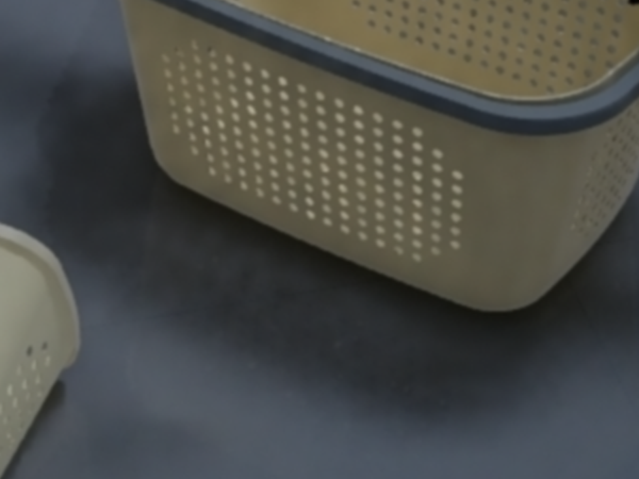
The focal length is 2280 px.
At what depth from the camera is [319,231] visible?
1342mm

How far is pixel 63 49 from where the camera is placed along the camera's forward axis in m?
1.520

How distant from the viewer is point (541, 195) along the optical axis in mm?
1244

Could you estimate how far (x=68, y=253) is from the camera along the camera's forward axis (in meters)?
1.363

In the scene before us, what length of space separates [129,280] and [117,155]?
11.9 centimetres

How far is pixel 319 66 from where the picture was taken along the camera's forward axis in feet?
3.990

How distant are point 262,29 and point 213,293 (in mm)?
186

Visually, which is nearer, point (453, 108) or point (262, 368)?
point (453, 108)

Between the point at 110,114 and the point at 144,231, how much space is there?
0.392ft

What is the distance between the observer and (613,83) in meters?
1.209

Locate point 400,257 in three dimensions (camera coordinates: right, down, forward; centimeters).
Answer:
(4.7, 1.0, 131.7)

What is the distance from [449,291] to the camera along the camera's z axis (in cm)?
131.5

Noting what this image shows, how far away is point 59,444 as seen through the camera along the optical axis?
124.3cm

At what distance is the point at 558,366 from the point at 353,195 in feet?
0.495

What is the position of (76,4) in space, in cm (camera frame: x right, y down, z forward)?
(-16.7, -16.2, 156.1)

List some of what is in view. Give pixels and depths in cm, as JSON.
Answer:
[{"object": "medium cream basket", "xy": [345, 112], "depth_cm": 125.7}]
